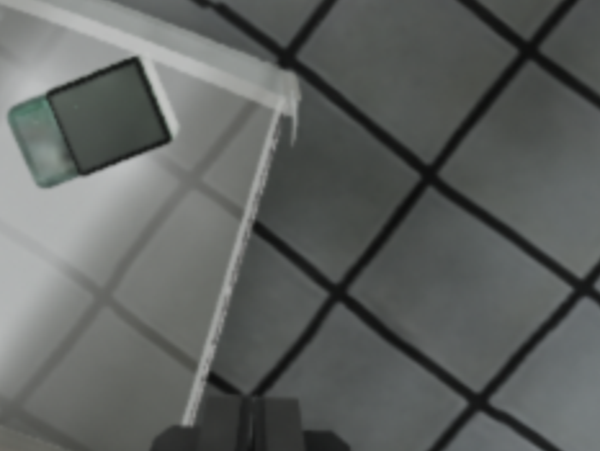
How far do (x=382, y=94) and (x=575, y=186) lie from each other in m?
0.053

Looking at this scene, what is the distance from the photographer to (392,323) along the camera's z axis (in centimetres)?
26.0

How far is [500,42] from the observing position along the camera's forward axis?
24.3 centimetres

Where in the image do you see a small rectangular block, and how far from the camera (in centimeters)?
(39,124), 21.0 centimeters

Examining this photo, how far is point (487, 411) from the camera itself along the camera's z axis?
0.267m

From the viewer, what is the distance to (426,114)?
0.247 metres

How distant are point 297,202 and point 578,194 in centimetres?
6.9

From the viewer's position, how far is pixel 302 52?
242mm

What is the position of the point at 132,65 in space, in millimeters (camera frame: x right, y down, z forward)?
(-35, -33, 207)

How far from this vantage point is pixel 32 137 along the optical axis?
0.211 meters

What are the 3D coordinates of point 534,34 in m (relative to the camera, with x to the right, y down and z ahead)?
(0.056, -0.046, 0.243)

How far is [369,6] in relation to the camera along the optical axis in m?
0.240

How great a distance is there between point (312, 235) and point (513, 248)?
5.0cm

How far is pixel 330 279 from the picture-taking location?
257 millimetres
